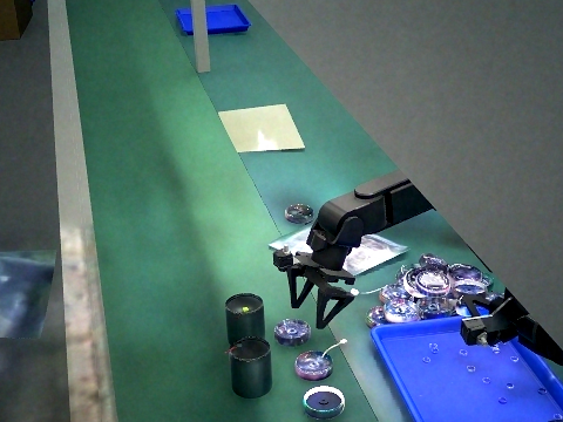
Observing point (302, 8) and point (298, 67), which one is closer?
point (302, 8)

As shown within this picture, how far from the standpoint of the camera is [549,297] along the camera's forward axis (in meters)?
0.798

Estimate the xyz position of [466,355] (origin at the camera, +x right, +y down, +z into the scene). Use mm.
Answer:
(313, 245, 1541)

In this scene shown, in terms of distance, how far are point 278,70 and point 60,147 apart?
862mm

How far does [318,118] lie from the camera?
2.600 m

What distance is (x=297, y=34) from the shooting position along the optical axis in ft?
5.162

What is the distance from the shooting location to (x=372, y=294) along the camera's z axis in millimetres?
1730

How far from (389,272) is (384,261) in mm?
44

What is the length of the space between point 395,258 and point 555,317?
106.8cm

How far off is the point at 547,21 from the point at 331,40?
0.658 metres

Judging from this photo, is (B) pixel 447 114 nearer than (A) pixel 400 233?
Yes

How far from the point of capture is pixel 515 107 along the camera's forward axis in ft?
2.655

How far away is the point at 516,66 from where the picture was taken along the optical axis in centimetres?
79.6

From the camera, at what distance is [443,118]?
0.977m

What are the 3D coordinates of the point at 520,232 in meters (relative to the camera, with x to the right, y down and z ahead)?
(0.220, 0.020, 0.836)

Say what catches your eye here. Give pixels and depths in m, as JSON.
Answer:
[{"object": "long pale side rail", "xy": [90, 340], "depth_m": 1.619}, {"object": "black cylindrical container", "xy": [248, 375], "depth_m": 1.439}]

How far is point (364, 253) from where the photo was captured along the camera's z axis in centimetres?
184.4

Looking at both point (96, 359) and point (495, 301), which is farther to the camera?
point (96, 359)
